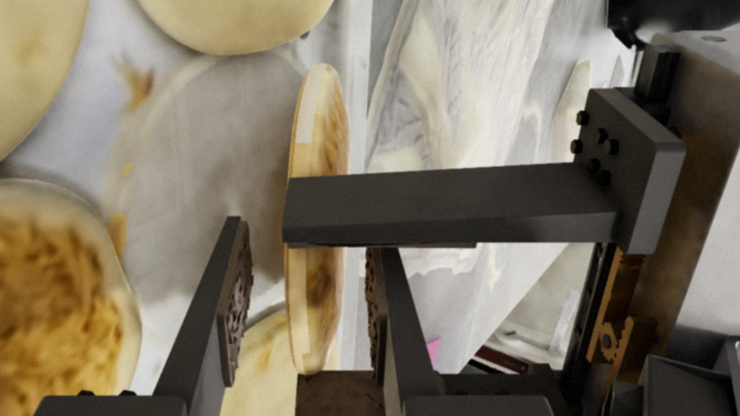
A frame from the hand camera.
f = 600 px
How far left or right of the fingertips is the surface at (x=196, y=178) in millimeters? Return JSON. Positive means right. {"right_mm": -37}
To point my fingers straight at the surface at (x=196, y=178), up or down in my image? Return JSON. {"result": "up"}
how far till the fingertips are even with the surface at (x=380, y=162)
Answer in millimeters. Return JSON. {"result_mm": 122}
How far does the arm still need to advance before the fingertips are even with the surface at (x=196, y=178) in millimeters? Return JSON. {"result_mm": 17}
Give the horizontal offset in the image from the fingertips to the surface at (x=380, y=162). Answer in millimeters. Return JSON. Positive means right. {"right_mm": 32}
